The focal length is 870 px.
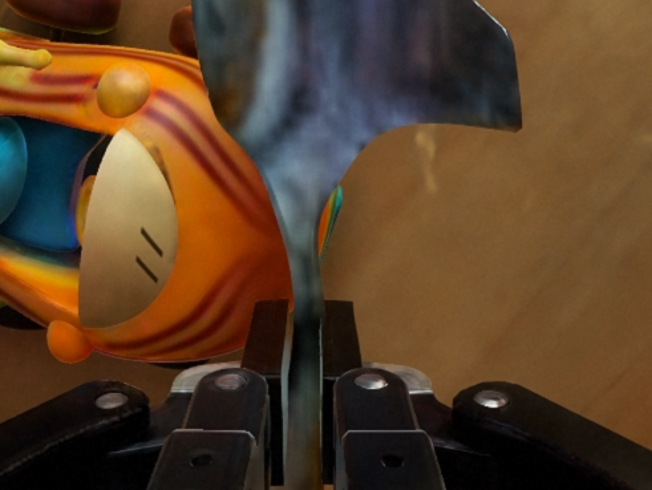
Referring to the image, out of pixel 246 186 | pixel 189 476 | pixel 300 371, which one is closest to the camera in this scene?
pixel 189 476

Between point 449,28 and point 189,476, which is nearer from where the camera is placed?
point 189,476

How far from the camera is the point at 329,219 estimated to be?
233 millimetres

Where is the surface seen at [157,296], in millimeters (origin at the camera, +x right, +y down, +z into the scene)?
(-38, 12, 195)

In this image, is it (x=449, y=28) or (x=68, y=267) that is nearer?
(x=449, y=28)

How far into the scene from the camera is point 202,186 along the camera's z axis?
0.191 metres

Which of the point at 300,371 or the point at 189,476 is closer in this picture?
the point at 189,476

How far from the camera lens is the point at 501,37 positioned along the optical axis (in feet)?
0.471

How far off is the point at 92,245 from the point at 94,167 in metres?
0.044

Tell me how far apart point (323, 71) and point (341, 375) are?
6.0cm

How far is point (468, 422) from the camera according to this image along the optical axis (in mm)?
130

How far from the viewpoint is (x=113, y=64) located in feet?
0.644

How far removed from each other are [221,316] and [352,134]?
59mm

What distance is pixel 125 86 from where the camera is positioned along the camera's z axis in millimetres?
185

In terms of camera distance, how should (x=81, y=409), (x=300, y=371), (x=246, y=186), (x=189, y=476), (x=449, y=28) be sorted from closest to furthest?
1. (x=189, y=476)
2. (x=81, y=409)
3. (x=449, y=28)
4. (x=300, y=371)
5. (x=246, y=186)

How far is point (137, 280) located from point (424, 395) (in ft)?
0.244

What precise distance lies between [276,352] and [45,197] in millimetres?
89

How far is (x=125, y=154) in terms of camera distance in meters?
0.184

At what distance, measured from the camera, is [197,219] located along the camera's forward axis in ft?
0.628

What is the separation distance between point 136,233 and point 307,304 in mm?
43

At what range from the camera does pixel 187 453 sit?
0.361 ft

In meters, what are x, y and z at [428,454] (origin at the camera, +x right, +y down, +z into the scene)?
(0.013, 0.027, 0.111)

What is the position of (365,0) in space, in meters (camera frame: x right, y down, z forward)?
(0.007, -0.045, 0.160)
